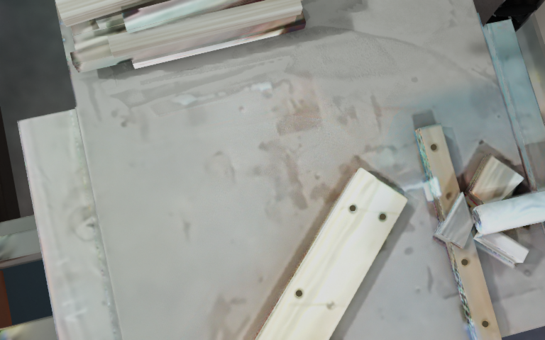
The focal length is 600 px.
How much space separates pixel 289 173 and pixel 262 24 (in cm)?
16.7

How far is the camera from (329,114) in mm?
680

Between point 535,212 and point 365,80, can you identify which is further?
point 365,80

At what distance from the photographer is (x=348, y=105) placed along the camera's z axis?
2.244 ft

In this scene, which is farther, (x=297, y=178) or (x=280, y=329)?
(x=297, y=178)

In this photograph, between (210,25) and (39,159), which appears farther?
(39,159)

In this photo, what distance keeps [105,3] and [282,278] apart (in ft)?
1.118

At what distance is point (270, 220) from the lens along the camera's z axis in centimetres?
65.5

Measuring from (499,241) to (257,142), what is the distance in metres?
0.287

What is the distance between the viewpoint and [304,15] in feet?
2.289

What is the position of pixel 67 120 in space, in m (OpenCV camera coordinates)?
(-0.232, -0.057, 0.676)

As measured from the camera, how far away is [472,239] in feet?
2.141

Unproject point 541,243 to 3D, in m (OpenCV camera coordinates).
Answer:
(0.305, 0.083, 0.676)

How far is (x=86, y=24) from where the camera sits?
2.117 ft

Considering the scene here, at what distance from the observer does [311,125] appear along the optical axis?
677 mm

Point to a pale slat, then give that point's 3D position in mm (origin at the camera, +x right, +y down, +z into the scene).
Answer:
(282, 10), at (11, -169, 631)

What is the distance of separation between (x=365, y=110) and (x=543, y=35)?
103.8 cm

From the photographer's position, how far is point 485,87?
70.1cm
